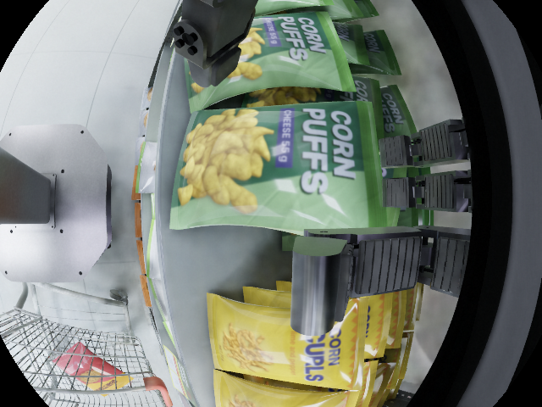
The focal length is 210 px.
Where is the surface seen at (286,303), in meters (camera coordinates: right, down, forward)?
(0.020, 0.128, 0.245)

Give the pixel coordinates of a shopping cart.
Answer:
(157, 384)

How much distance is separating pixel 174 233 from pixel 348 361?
0.25 m

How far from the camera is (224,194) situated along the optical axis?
0.19 meters

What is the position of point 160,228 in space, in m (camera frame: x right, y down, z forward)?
(-0.127, 0.029, 0.214)

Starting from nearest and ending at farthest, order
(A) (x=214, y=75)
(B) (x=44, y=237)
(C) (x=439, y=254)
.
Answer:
(C) (x=439, y=254), (A) (x=214, y=75), (B) (x=44, y=237)

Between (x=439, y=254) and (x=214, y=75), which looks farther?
(x=214, y=75)

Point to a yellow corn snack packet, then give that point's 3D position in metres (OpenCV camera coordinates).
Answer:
(336, 362), at (0.071, 0.172, 0.170)

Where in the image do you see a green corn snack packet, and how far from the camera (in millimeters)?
(303, 149), 177 millimeters

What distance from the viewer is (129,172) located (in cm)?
87.8

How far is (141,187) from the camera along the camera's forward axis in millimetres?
485

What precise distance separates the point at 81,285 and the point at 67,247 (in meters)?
0.47

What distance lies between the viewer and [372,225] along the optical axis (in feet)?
0.57

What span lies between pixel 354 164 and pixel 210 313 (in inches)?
9.53

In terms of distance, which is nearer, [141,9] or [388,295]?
[388,295]

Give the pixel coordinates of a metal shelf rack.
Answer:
(182,384)

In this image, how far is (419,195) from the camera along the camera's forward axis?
0.413 ft

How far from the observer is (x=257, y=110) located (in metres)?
0.20

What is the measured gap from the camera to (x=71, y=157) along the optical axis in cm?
43.3

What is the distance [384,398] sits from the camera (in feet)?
0.87

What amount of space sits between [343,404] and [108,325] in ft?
3.74
